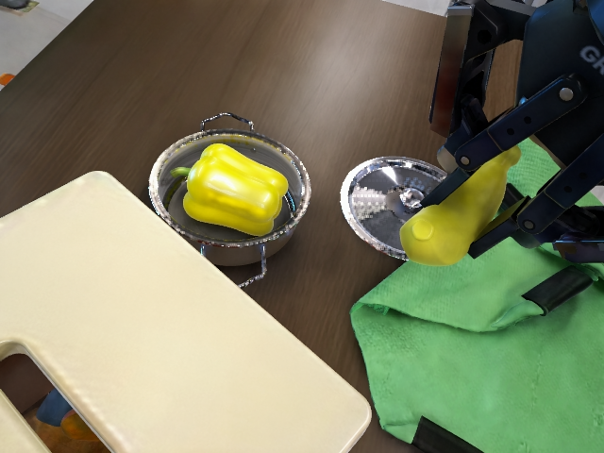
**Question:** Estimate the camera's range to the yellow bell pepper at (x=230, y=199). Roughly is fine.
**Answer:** It's about 0.33 m away.

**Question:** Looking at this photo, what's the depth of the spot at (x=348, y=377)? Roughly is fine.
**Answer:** It's roughly 0.31 m from the lens.

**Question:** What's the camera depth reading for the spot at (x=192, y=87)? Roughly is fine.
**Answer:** Estimated at 0.45 m.

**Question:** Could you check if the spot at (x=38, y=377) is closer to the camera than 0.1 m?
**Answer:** no

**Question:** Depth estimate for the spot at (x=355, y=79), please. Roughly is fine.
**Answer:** Its depth is about 0.48 m.

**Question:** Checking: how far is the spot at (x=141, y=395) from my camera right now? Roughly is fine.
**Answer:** The camera is 0.17 m from the spot at (x=141, y=395).

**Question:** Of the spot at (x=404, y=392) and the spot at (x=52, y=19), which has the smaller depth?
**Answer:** That would be the spot at (x=404, y=392).

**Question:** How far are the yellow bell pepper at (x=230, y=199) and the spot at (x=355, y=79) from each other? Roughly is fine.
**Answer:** 0.21 m

